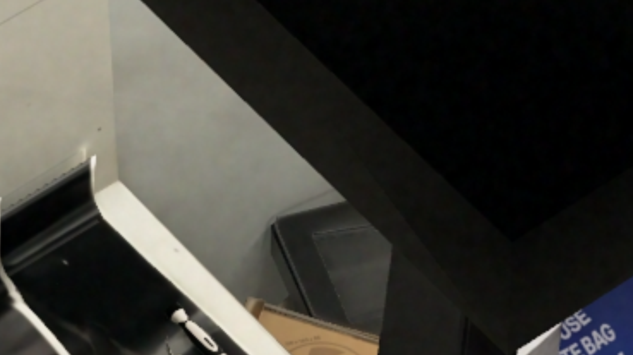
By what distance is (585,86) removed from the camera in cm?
263.8

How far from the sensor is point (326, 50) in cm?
265.5

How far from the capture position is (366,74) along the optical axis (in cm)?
264.4

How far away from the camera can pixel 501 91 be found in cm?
263.6

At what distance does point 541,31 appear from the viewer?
2.663 m

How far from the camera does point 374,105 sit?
263.1cm

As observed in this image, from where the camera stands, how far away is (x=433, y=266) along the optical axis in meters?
2.664

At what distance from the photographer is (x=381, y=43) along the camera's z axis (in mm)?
2658
